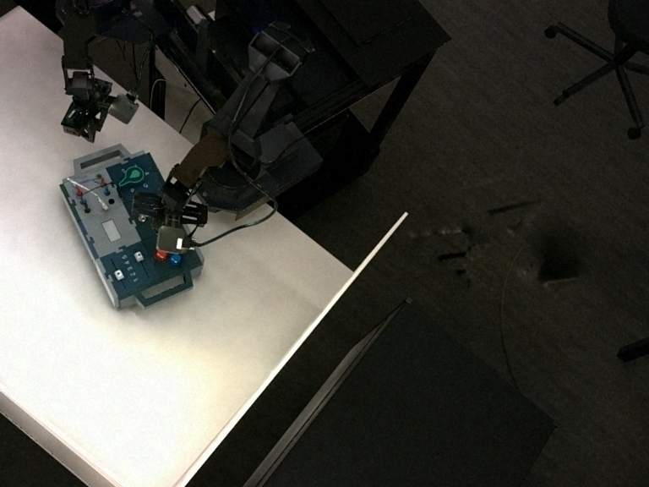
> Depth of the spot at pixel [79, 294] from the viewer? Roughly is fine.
~5 feet
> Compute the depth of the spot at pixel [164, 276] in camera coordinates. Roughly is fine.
~5 feet
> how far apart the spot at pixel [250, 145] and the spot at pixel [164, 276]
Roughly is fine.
~1 foot
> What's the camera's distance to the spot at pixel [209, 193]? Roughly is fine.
~5 feet
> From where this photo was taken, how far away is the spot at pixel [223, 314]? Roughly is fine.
~6 feet
